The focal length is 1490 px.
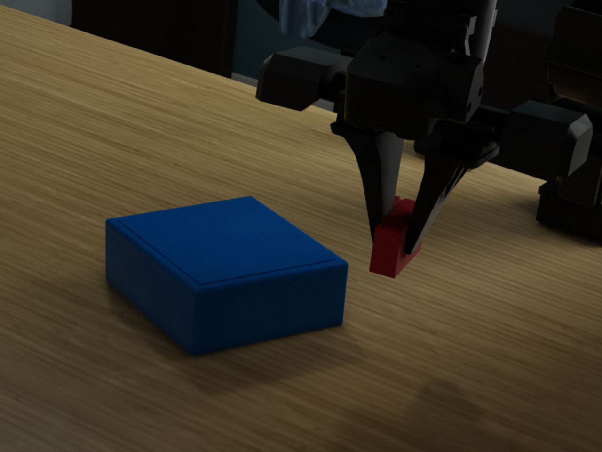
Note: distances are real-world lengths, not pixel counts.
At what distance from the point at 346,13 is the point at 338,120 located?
1301mm

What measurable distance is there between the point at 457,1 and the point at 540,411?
9.52 inches

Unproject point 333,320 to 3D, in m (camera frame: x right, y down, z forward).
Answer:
(0.020, 0.059, 0.926)

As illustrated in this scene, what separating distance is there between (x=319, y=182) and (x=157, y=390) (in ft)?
1.119

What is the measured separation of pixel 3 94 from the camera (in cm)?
123.9

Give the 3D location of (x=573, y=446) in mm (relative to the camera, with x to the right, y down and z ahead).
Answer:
(152, 123, 832)

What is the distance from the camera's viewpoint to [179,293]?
2.864 feet

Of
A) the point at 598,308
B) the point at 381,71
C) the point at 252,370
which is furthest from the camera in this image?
the point at 598,308

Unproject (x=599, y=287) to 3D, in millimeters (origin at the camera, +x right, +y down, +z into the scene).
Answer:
(205, 43, 1024)

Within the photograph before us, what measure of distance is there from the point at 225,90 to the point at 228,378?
49.6 centimetres

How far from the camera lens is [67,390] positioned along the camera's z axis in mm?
827

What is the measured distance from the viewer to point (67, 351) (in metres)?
0.867

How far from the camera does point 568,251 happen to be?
1.073 m

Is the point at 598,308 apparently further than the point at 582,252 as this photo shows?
No

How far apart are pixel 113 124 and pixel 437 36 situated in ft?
1.498

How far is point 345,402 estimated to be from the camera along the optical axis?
848 millimetres

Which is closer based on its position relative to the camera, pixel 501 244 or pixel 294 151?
pixel 501 244

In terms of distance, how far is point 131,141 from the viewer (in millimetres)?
1175

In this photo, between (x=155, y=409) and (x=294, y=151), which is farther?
(x=294, y=151)

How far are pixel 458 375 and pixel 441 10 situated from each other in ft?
0.732

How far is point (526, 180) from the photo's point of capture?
1191mm

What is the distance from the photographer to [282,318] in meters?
0.902

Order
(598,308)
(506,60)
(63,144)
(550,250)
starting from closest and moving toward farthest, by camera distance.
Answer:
(598,308)
(550,250)
(63,144)
(506,60)
